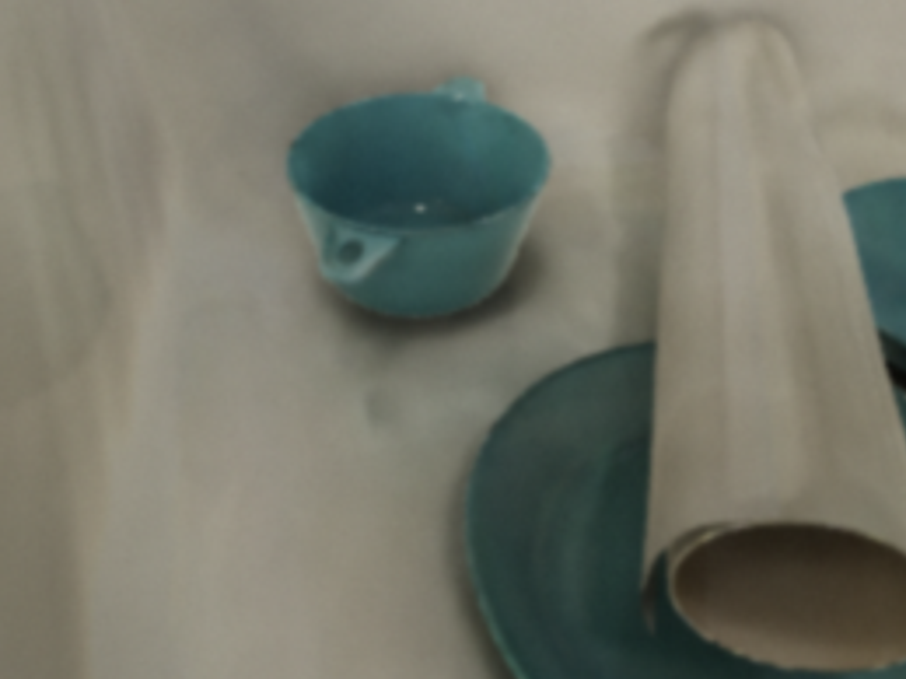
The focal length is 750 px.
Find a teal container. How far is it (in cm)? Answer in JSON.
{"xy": [365, 190], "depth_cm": 32.3}
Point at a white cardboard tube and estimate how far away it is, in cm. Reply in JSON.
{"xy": [795, 509], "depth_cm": 12.6}
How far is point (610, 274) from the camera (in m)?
0.296
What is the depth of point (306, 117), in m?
0.338
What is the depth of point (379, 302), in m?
0.275
